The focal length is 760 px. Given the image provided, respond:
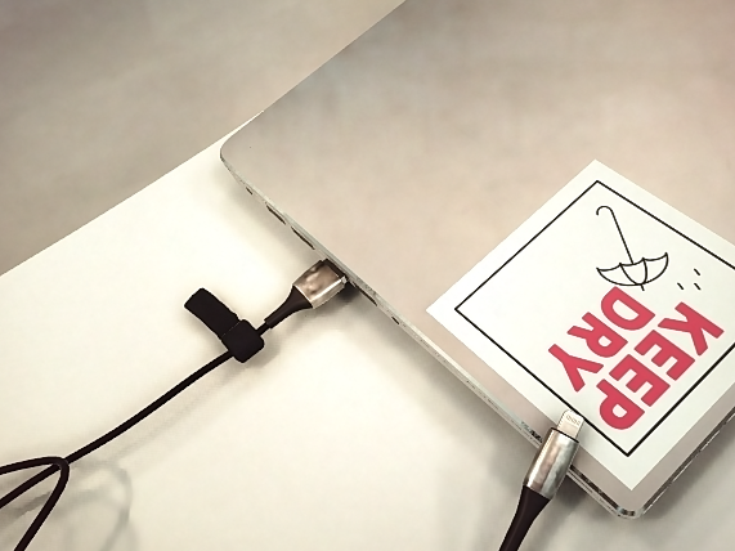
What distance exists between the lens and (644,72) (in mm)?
311

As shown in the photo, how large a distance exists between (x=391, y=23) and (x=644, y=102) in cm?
12.4

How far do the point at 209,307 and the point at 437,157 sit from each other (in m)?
0.112

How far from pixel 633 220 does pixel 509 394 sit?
81 mm

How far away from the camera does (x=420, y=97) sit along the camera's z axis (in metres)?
0.330

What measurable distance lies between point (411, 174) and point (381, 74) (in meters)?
0.061

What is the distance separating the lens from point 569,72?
31.9cm

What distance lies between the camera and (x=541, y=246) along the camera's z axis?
27.8 cm

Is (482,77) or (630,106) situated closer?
(630,106)

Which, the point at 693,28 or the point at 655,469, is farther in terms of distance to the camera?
the point at 693,28

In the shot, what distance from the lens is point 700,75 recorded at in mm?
304

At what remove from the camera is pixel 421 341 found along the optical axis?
27.7cm

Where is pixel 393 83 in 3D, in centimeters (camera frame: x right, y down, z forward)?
(1.1, -8.5, 33.8)

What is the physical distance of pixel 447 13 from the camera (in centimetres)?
35.4

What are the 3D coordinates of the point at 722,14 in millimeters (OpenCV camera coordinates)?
(149, -109, 319)

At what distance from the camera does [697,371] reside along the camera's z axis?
24.2cm

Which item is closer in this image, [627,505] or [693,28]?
[627,505]
